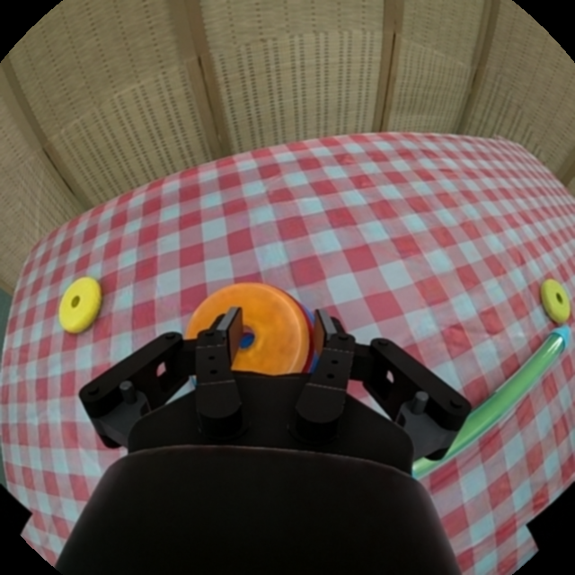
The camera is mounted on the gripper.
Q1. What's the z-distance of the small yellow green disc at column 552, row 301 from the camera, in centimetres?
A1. Around 20.1 cm.

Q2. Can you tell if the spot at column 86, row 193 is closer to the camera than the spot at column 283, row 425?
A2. No.

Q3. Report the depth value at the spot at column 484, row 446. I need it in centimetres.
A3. Around 15.4 cm.

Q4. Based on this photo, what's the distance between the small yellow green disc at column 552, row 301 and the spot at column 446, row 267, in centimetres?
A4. Around 18.0 cm.

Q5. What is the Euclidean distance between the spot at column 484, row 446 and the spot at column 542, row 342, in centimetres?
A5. Around 16.0 cm.

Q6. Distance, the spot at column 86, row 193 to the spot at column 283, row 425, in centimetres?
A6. Around 95.6 cm.

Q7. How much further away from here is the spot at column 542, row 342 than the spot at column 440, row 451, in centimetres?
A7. Around 13.1 cm.

